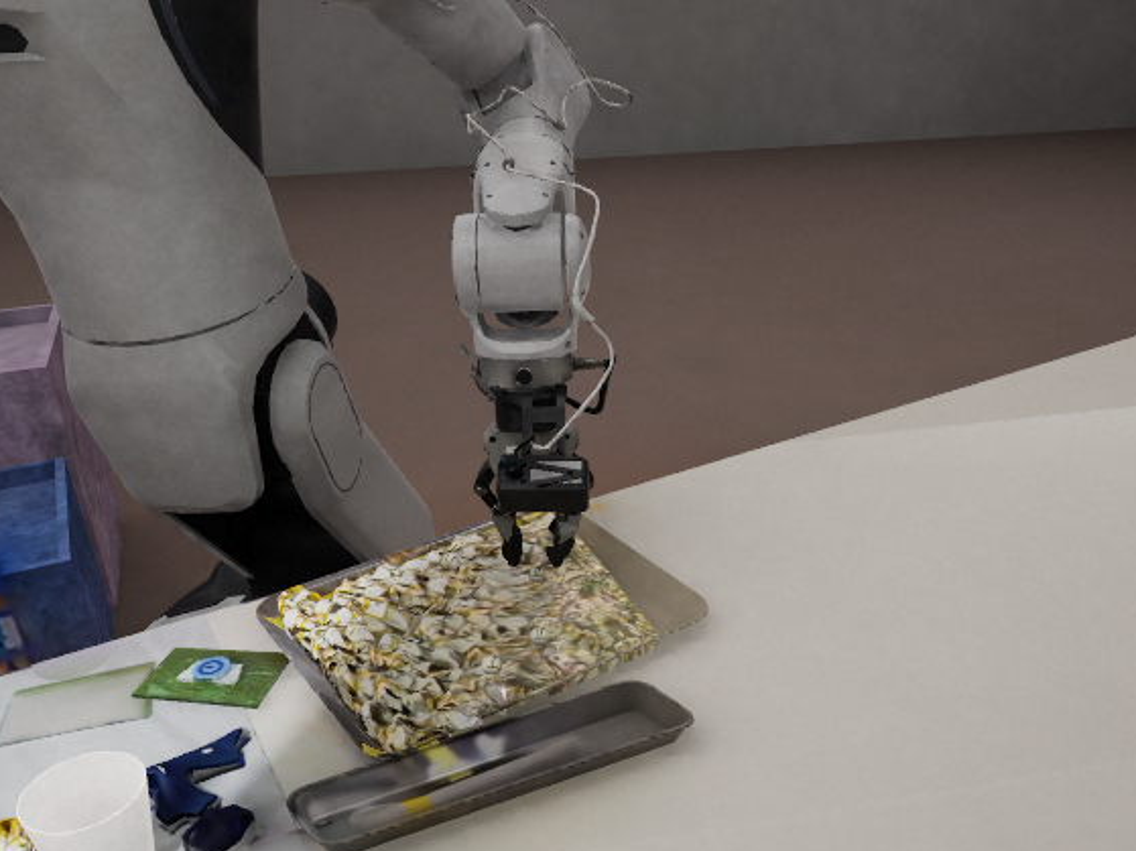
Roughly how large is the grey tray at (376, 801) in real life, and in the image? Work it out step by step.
Actual size ≈ 26.8 cm
Edges: (302, 828), (678, 703)
Apparent size = √((678 − 302)² + (828 − 703)²) = 396 px
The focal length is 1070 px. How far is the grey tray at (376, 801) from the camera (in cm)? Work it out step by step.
Depth = focal length × actual size / apparent size = 1070 × 26.8 / 396 = 72.4 cm
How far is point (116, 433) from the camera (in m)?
1.01
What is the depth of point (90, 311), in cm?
95.3
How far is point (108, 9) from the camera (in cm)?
78.2
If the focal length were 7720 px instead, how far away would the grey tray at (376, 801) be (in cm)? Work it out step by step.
Depth = focal length × actual size / apparent size = 7720 × 26.8 / 396 = 522.5 cm
